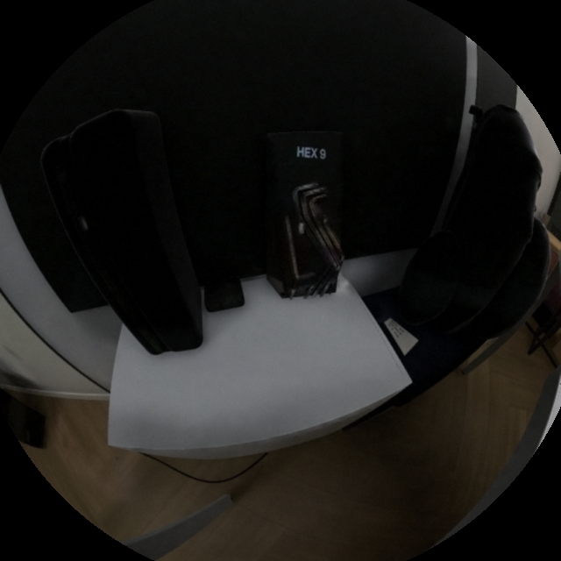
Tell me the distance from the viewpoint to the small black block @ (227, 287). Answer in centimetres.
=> 33.2
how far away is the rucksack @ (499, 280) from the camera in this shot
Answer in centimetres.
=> 19.7
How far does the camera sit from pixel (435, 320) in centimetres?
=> 32.5
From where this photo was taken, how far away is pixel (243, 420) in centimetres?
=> 20.6
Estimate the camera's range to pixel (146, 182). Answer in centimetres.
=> 13.7
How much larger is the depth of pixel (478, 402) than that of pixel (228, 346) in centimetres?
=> 27.5
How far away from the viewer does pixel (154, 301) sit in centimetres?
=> 19.4
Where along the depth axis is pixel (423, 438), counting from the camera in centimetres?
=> 51.9
